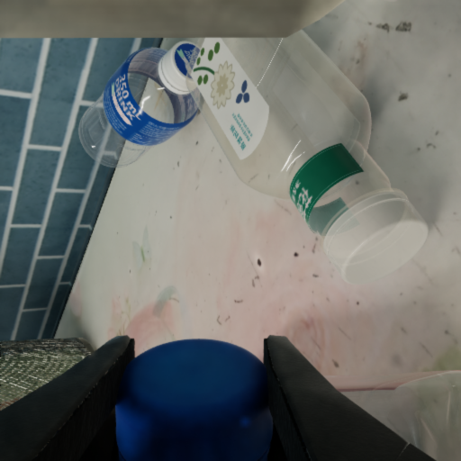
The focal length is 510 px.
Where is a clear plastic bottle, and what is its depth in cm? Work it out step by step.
Location: (114, 122)
Opposite edges: (110, 76), (155, 144)
Size in the image = √((155 − 110)² + (144 − 76)²) = 82 px
Actual size ≈ 6.0 cm
Depth = focal length × actual size ÷ size in the image = 510 × 6.0 ÷ 82 = 37.3 cm
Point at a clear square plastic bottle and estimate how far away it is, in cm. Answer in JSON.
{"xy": [298, 90], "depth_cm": 22.0}
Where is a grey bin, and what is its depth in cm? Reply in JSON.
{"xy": [39, 344], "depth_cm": 59.2}
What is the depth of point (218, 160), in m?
0.373
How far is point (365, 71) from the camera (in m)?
0.256
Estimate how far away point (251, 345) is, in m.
0.337
